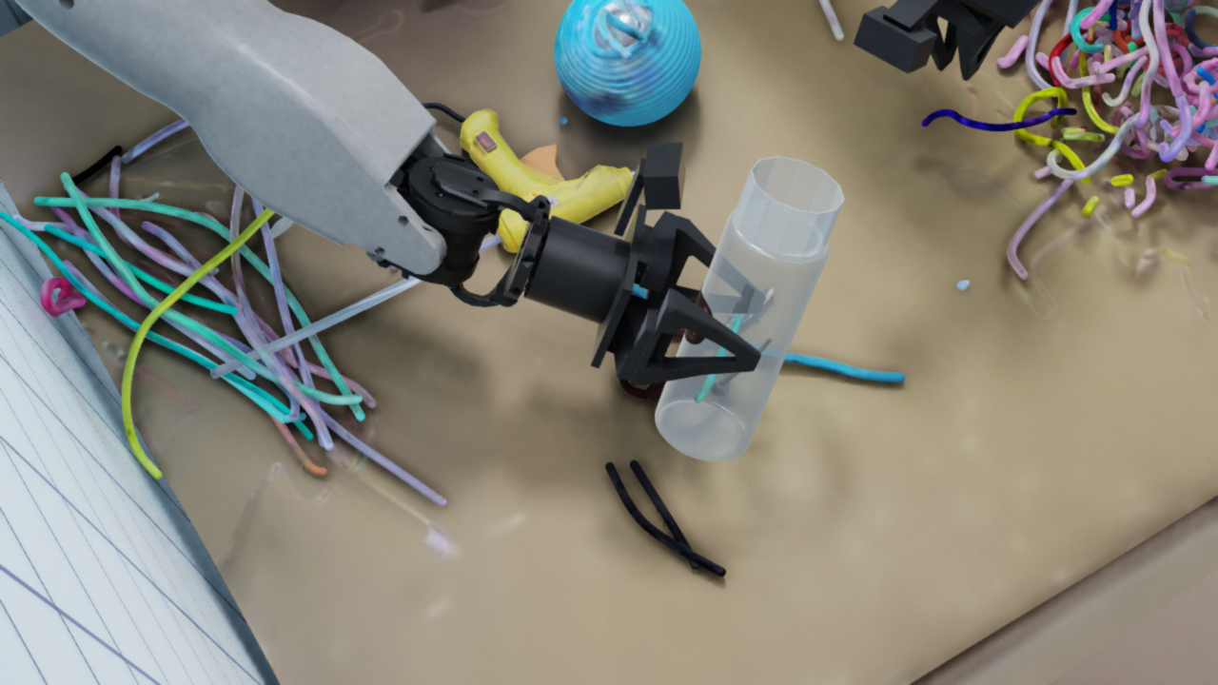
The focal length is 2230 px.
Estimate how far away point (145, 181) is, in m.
1.61
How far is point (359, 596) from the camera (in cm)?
152.0
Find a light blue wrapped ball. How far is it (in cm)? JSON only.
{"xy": [630, 86], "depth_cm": 154.2}
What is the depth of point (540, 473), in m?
1.55
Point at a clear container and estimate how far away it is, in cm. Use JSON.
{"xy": [773, 295], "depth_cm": 141.2}
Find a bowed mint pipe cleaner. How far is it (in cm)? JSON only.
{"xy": [134, 203], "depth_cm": 159.2}
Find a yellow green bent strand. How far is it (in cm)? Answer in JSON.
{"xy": [131, 355], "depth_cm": 155.3}
